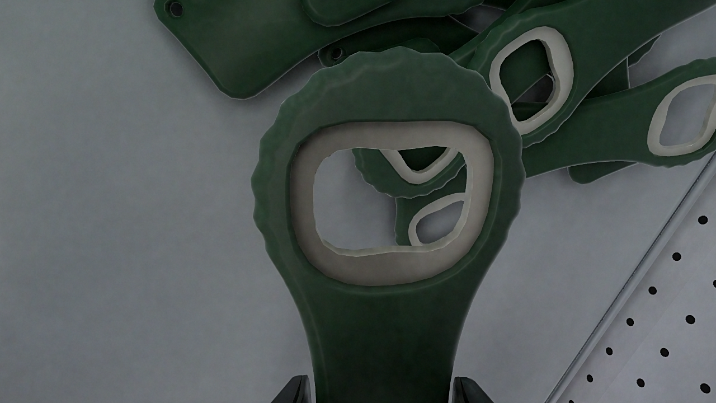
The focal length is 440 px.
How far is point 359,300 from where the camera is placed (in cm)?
7.5

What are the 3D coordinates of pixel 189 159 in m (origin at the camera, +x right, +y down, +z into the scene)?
(-0.059, -0.015, 0.152)

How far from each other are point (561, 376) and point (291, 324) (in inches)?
7.75

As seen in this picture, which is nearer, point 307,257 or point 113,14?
point 307,257

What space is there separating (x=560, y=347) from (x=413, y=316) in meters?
0.237

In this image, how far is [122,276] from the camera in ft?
0.546

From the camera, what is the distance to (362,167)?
14.6 cm

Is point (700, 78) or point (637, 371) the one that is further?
point (637, 371)

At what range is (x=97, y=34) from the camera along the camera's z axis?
0.127 metres

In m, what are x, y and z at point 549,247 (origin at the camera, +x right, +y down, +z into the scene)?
(0.098, 0.023, 0.224)

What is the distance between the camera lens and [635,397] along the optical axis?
263mm

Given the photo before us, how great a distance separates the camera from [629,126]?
0.167m

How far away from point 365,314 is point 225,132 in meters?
0.098

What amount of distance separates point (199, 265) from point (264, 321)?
0.042m

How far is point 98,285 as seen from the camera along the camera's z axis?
0.543 feet

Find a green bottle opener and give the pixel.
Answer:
[390, 315]

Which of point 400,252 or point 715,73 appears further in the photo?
point 715,73

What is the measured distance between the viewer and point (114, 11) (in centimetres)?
12.5
